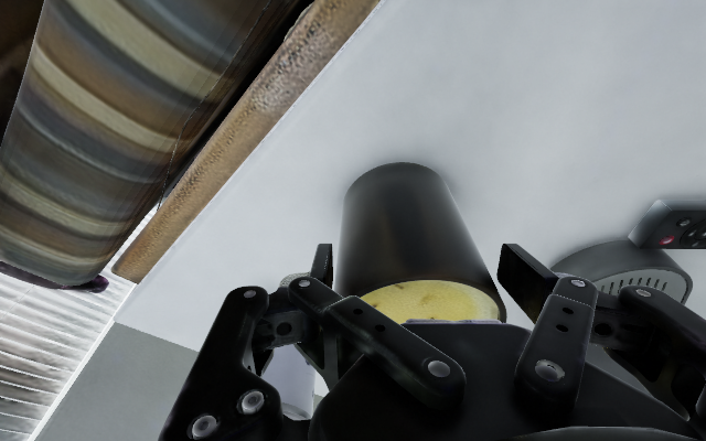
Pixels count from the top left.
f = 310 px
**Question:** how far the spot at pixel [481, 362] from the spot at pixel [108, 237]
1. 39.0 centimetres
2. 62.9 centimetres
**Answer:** 1. 39.0 centimetres

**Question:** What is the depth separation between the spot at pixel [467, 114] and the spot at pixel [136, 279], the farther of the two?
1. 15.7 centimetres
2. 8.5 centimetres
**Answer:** 1. 15.7 centimetres

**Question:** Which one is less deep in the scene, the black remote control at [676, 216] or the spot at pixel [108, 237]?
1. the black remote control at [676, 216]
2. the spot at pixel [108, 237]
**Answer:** 1. the black remote control at [676, 216]

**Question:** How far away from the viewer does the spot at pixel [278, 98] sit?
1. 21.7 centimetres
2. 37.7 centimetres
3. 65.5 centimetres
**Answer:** 1. 21.7 centimetres

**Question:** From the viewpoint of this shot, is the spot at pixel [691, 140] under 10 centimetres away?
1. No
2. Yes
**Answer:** 1. No

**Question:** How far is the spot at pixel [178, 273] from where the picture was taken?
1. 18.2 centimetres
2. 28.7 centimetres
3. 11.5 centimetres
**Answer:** 2. 28.7 centimetres

